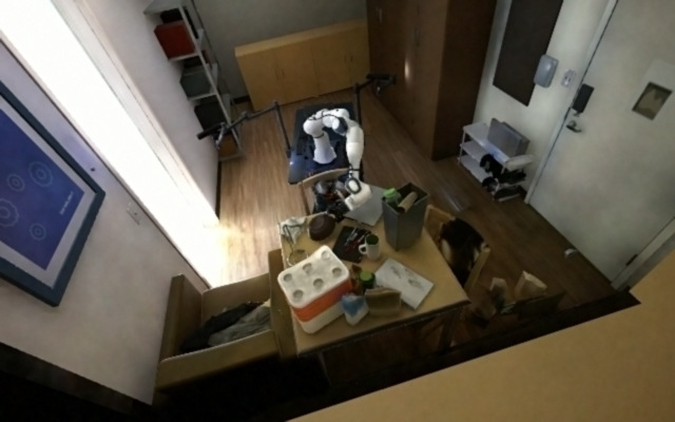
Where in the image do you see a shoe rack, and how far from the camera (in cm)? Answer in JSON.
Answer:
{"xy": [478, 138], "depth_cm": 301.1}

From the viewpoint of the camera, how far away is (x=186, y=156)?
2876mm

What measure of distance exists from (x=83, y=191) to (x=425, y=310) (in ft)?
5.676

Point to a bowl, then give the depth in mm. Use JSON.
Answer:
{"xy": [321, 230], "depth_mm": 1905}

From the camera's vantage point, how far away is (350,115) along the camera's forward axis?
298.9 centimetres

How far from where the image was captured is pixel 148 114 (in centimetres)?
236.3

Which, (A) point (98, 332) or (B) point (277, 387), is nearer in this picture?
(A) point (98, 332)

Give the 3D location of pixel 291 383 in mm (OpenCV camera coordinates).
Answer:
(-262, 984, 1739)

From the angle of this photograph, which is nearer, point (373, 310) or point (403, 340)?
point (373, 310)

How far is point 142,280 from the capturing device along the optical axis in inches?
66.51

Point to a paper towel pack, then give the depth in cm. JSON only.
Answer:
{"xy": [320, 294], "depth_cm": 136.1}

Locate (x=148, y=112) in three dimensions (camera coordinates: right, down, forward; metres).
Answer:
(-1.462, -0.761, 2.353)

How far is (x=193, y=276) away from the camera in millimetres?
2328

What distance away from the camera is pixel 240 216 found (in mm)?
3338

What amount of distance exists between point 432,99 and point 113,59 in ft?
8.778

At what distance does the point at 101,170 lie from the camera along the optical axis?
62.92 inches

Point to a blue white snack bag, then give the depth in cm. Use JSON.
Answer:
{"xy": [354, 303], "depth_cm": 137.8}

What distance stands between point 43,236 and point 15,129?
1.374 feet

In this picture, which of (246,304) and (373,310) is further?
(246,304)

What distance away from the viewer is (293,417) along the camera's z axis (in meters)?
1.964

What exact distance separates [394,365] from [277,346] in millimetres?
928
